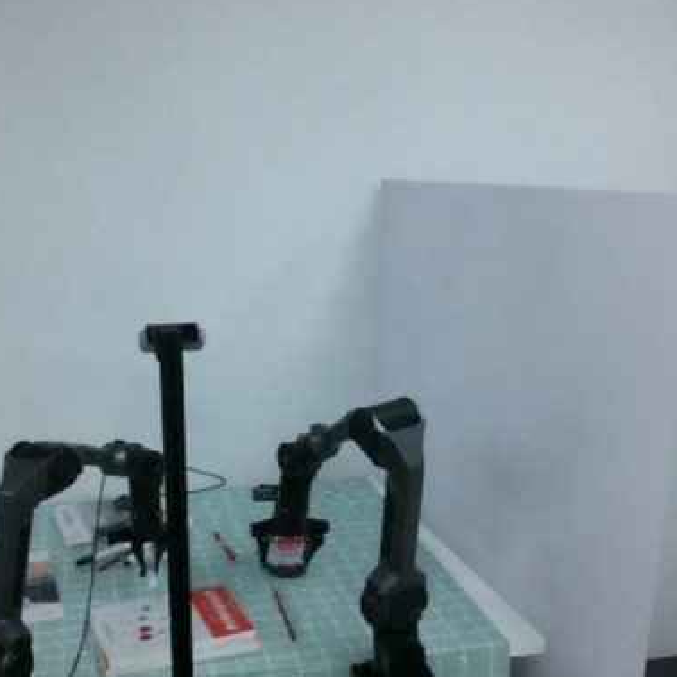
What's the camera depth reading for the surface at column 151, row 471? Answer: 1.40m or so.
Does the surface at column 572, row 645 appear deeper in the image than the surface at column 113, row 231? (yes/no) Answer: No.
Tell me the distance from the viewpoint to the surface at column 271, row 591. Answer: Close to 1.56m.
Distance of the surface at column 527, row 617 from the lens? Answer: Close to 1.50m.
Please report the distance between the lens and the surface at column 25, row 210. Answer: The camera is 1.80m from the surface at column 25, row 210.
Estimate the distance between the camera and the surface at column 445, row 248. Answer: 1.73m.
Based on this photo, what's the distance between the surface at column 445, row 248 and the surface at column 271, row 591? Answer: That's roughly 0.76m.
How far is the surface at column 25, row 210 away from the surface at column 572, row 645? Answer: Somewhere around 1.39m.
